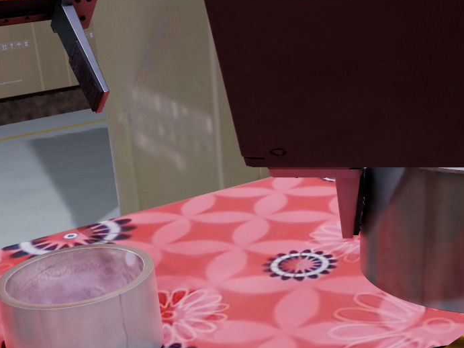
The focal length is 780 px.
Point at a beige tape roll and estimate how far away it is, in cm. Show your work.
Position in the image: (88, 312)
Opposite edges: (2, 332), (159, 301)
Span in the image = sqrt((159 - 2)**2 + (332 - 301)**2) = 160 px
Actual span ~ 8.4 cm
Depth = focal length * actual span / span in the image = 780 * 8.4 / 160 = 41.0 cm
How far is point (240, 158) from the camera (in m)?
1.284
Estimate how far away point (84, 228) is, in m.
0.644
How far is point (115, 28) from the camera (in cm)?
167.3
